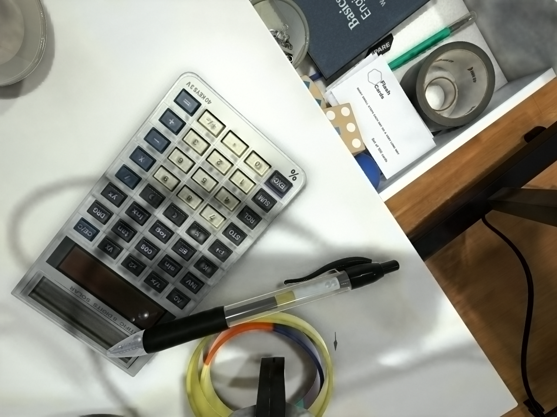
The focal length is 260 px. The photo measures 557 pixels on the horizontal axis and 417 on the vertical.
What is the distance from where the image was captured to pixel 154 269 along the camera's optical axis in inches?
4.89

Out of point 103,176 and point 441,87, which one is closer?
point 103,176

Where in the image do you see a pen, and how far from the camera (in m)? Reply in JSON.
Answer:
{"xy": [362, 273], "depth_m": 0.128}

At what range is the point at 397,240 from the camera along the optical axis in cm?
13.8

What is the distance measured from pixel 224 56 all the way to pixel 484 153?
1.051 meters

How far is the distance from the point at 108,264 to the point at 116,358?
49 millimetres

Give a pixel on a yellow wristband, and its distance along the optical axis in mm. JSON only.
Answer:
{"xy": [288, 318], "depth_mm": 133}

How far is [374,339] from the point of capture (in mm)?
147

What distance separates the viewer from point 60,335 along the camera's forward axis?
14.1cm

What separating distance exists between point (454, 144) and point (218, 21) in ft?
1.030

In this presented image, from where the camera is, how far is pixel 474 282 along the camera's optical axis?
96.1cm

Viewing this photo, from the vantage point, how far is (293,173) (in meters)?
0.119

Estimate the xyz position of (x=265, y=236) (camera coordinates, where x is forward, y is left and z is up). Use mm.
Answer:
(136, 7, -14)

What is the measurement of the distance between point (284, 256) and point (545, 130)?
1047 mm

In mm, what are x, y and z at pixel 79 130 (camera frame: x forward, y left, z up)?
(124, 94, 37)

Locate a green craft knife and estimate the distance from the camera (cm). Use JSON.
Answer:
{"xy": [425, 46], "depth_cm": 34.7}

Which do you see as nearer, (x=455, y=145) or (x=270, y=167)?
(x=270, y=167)

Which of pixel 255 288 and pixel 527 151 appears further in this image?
pixel 527 151

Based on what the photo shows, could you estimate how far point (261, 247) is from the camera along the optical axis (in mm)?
137

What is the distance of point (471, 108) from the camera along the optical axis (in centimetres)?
33.4

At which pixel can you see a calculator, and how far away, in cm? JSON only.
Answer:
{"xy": [169, 235], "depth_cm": 12.1}
